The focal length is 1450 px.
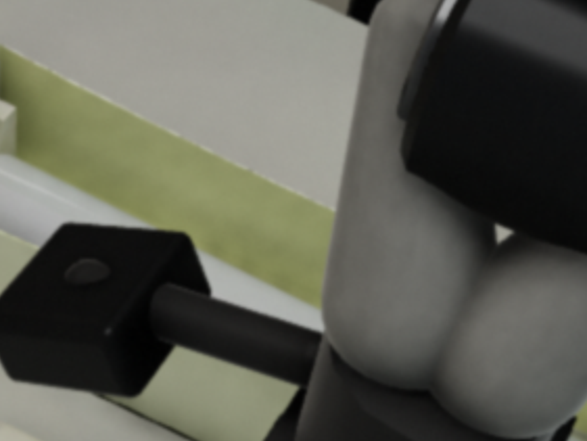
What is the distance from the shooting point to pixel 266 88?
67.4 cm

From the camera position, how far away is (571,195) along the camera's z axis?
27.8cm

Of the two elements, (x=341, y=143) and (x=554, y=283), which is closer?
(x=554, y=283)

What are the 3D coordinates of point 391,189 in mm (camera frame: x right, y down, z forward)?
(20, -6, 297)

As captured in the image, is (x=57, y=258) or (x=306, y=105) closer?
(x=57, y=258)

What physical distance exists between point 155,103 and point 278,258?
0.391 feet

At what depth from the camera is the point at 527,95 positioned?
274mm

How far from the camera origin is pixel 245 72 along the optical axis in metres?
0.680

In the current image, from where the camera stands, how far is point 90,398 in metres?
0.545

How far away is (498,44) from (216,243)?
0.324 metres

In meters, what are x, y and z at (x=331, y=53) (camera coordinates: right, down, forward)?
(0.018, -0.080, 0.698)

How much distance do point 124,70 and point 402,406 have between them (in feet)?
1.282

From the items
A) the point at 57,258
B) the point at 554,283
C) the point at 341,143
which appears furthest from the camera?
the point at 341,143

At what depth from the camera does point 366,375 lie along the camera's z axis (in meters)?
0.309

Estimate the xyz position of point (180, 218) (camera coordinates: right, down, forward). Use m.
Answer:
(-0.045, -0.001, 0.587)

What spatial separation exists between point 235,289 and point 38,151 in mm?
118

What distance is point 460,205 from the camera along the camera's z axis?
29.8cm

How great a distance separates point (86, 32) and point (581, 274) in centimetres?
43.2

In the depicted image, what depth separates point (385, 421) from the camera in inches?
11.91

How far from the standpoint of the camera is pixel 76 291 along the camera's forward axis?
0.356 meters

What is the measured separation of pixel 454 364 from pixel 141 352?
8.7 cm

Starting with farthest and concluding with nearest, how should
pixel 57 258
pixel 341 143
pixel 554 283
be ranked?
pixel 341 143 → pixel 57 258 → pixel 554 283
